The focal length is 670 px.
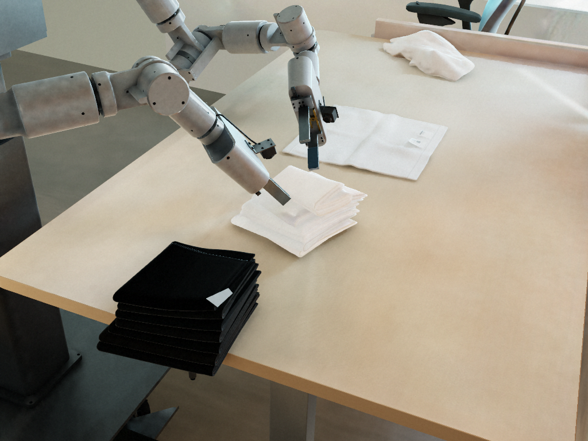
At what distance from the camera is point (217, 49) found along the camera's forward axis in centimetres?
152.8

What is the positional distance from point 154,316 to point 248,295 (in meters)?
0.14

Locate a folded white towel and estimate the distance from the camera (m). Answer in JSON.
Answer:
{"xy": [311, 186], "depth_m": 1.167}

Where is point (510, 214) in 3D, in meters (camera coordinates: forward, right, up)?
(1.293, 0.419, 0.012)

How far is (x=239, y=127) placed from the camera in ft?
5.22

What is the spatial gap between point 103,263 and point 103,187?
0.26m

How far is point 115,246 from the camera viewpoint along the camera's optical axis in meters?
1.17

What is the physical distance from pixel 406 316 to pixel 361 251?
178 mm

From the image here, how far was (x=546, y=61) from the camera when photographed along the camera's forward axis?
2.04m

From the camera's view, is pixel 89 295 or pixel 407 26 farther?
pixel 407 26

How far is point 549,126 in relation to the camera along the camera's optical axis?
1647mm

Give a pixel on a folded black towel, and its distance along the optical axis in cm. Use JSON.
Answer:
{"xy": [216, 275], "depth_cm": 92.2}

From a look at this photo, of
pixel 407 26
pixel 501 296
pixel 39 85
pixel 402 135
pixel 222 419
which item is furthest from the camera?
pixel 407 26

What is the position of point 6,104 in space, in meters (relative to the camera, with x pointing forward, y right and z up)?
(0.873, -0.376, 0.151)

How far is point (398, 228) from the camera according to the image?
1.24 metres

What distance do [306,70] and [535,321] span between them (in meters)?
0.61

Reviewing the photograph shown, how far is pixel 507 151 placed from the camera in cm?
152.1

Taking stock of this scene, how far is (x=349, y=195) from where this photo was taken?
1.15 metres
